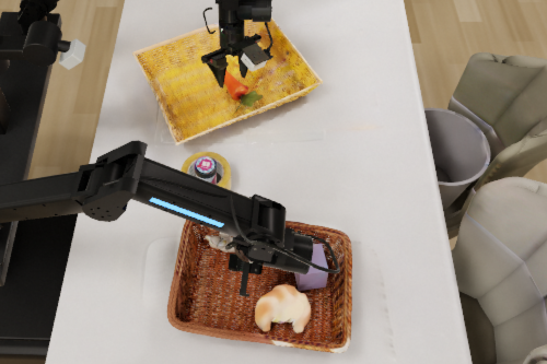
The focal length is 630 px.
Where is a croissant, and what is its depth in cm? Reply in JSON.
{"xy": [269, 308], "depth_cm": 119.8}
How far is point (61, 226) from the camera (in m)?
1.915
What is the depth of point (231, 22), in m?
1.363
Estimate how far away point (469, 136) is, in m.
1.630
